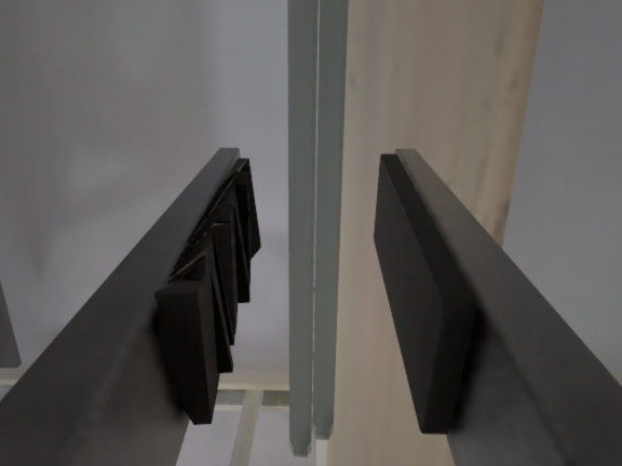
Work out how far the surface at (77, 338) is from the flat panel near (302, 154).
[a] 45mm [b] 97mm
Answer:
a
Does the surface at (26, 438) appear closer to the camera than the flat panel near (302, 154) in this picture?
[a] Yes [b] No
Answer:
a
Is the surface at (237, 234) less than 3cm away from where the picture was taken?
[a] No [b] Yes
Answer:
a
